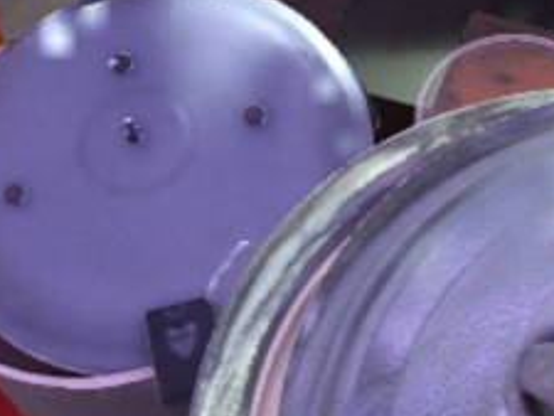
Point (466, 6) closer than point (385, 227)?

No.

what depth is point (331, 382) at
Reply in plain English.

I'd say 47.2 cm.

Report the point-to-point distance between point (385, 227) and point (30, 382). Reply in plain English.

That's roughly 44.5 cm.

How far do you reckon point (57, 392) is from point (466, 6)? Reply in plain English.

Estimated: 89.4 cm.

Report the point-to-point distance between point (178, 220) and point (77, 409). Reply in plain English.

It's about 17.7 cm.

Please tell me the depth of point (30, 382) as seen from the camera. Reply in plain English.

87.2 cm.

